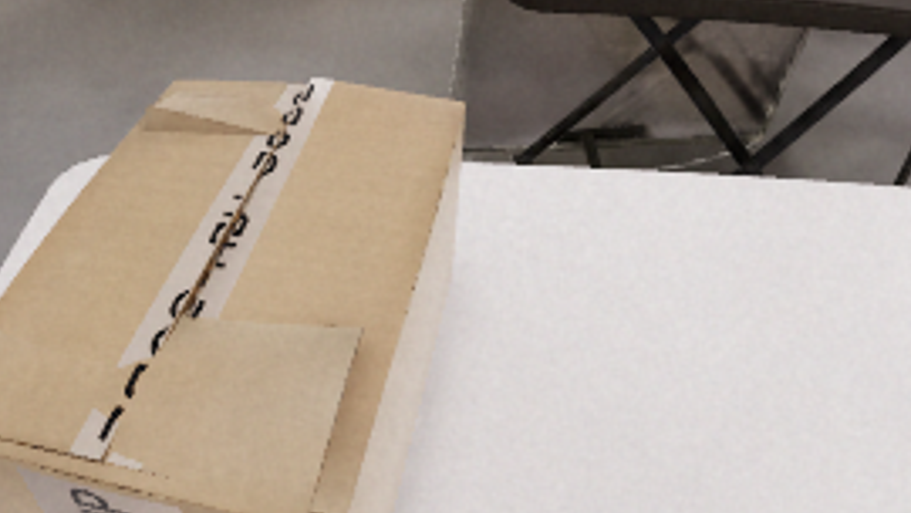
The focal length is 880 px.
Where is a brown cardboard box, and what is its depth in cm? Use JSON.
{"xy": [288, 379], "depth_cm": 25.3}
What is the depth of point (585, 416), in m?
0.376
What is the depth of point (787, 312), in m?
0.422
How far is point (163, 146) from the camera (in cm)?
35.8
